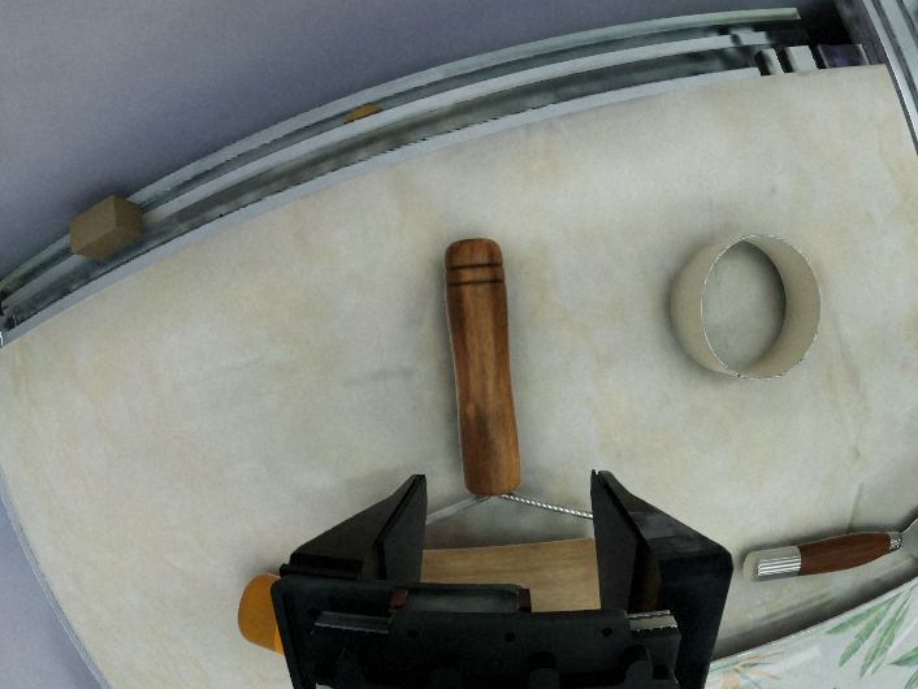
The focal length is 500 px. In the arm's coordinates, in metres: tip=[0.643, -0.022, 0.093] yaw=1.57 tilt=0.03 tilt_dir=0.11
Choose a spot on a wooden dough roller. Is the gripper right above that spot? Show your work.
Wooden dough roller: at (498, 453)
Where the gripper would land: (505, 480)
Error right in the picture: about -0.003 m
Error up in the picture: about 0.013 m
Picture right, in the arm's axes = (cos(yaw), sin(yaw)) = (cos(1.57), sin(1.57)) = (0.001, 1.000)
Picture up, in the arm's axes = (-sin(yaw), cos(yaw)) = (-1.000, 0.001)
Move = error right * picture right + error up * picture up = -0.003 * (0.001, 1.000) + 0.013 * (-1.000, 0.001) = (-0.013, -0.003) m
Target = tip + move = (0.643, -0.022) + (-0.013, -0.003) = (0.630, -0.025) m
Length of the move = sqrt((-0.013)^2 + (-0.003)^2) = 0.013 m
Lined up (within 0.02 m)? 0.013 < 0.02, so yes
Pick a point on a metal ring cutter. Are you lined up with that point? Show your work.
Metal ring cutter: at (791, 268)
Where the gripper would land: (505, 480)
Error right in the picture: about 0.145 m
Error up in the picture: about 0.096 m
Picture right, in the arm's axes = (cos(yaw), sin(yaw)) = (cos(1.57), sin(1.57)) = (0.001, 1.000)
Picture up, in the arm's axes = (-sin(yaw), cos(yaw)) = (-1.000, 0.001)
Move = error right * picture right + error up * picture up = 0.145 * (0.001, 1.000) + 0.096 * (-1.000, 0.001) = (-0.096, 0.145) m
Target = tip + move = (0.643, -0.022) + (-0.096, 0.145) = (0.547, 0.123) m
Length of the move = sqrt((-0.096)^2 + 0.145^2) = 0.174 m
Lined up (within 0.02 m)? 0.174 >= 0.02, so no
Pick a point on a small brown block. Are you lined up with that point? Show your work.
Small brown block: at (121, 217)
Where the gripper would land: (505, 480)
Error right in the picture: about -0.250 m
Error up in the picture: about 0.137 m
Picture right, in the arm's axes = (cos(yaw), sin(yaw)) = (cos(1.57), sin(1.57)) = (0.001, 1.000)
Picture up, in the arm's axes = (-sin(yaw), cos(yaw)) = (-1.000, 0.001)
Move = error right * picture right + error up * picture up = -0.250 * (0.001, 1.000) + 0.137 * (-1.000, 0.001) = (-0.137, -0.250) m
Target = tip + move = (0.643, -0.022) + (-0.137, -0.250) = (0.506, -0.272) m
Length of the move = sqrt((-0.137)^2 + (-0.250)^2) = 0.285 m
Lined up (within 0.02 m)? 0.285 >= 0.02, so no
